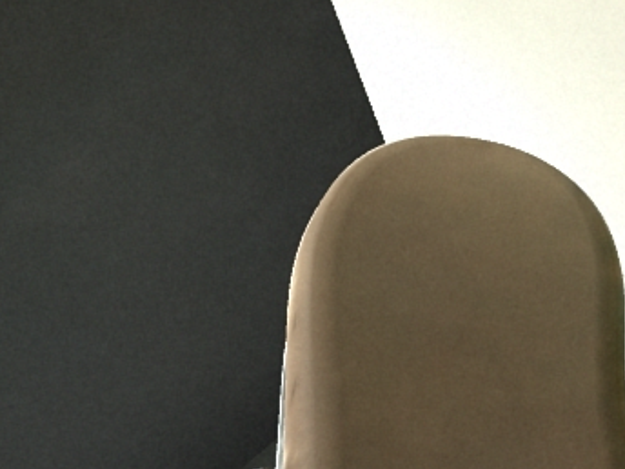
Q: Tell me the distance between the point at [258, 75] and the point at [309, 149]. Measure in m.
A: 0.264 m
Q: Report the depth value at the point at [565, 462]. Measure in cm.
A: 18.5 cm
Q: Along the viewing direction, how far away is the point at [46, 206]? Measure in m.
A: 1.796 m
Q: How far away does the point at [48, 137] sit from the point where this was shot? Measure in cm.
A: 174.3 cm
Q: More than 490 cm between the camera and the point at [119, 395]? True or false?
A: false
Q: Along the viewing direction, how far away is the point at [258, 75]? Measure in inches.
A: 76.9 in
